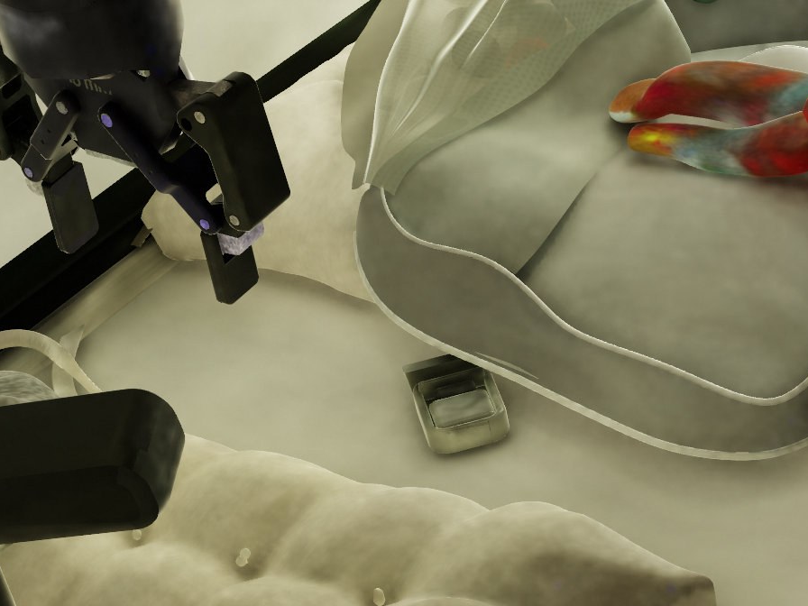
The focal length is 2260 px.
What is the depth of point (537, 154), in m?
1.127
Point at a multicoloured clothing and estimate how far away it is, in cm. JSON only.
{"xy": [776, 131], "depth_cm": 104.9}
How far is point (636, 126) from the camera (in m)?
1.129
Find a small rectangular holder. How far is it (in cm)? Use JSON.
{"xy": [443, 398], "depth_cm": 108.0}
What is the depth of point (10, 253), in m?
1.179
